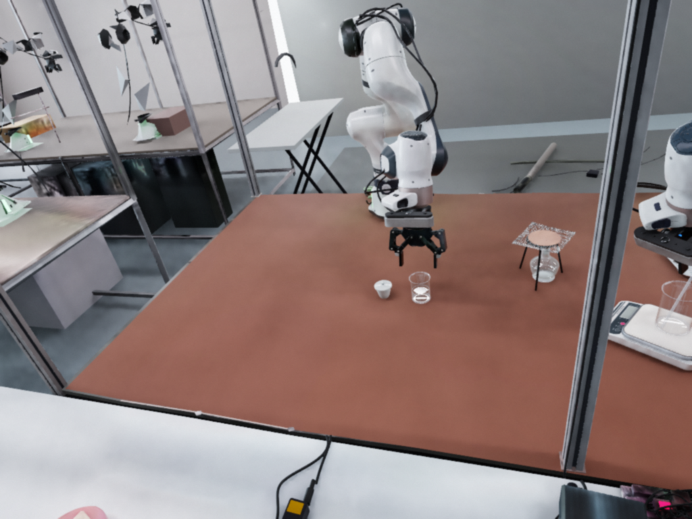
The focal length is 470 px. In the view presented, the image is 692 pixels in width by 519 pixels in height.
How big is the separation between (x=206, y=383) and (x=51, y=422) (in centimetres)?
38.2

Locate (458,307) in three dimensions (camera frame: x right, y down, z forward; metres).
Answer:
(0.305, 0.129, 1.266)

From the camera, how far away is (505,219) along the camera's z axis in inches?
64.09

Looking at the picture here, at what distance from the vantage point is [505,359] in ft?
3.551

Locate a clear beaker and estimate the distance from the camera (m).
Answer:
(419, 279), 1.317 m

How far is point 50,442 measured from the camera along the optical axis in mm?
1083

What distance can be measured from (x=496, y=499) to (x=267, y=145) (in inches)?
94.28

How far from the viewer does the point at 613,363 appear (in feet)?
3.356

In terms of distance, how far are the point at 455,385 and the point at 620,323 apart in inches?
16.52

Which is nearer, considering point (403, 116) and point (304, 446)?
point (304, 446)

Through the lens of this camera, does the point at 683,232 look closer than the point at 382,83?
Yes

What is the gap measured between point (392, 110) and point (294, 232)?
58.2 centimetres

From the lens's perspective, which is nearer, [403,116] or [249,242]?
[403,116]

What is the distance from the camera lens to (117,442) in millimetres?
1051

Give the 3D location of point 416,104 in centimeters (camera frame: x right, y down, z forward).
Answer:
(18.9, -41.5, 124.9)

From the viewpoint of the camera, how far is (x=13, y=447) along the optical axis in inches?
42.77

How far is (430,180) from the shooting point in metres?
1.175

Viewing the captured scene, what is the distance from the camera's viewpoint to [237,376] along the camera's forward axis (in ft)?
3.839
